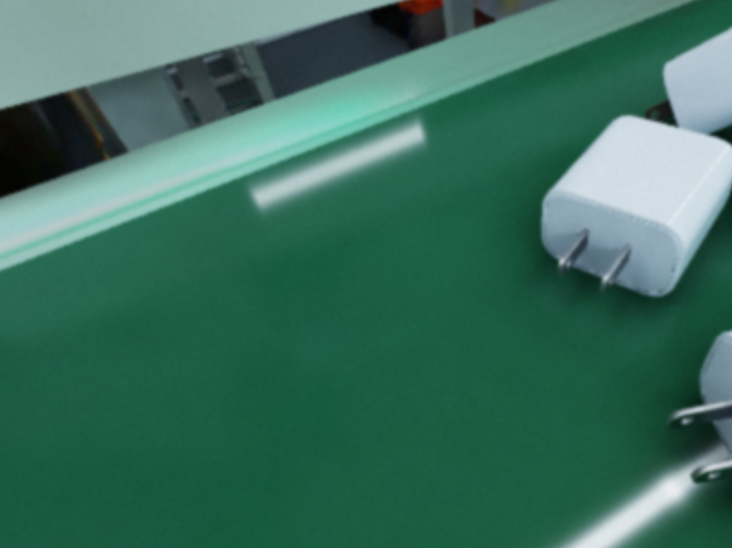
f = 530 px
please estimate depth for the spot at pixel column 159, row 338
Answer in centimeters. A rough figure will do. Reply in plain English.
The camera is separated from the spot at pixel column 159, row 338 by 17 centimeters.
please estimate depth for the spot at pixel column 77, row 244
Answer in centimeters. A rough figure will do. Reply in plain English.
The camera is separated from the spot at pixel column 77, row 244 by 22 centimeters.
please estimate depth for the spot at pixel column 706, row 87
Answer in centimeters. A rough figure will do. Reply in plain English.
The camera is separated from the spot at pixel column 706, row 87 by 16 centimeters.
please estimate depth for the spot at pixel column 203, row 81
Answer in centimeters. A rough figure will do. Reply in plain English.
The camera is separated from the spot at pixel column 203, row 81 by 90 centimeters.
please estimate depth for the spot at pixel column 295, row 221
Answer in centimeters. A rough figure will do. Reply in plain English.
The camera is separated from the spot at pixel column 295, row 221 by 20 centimeters.
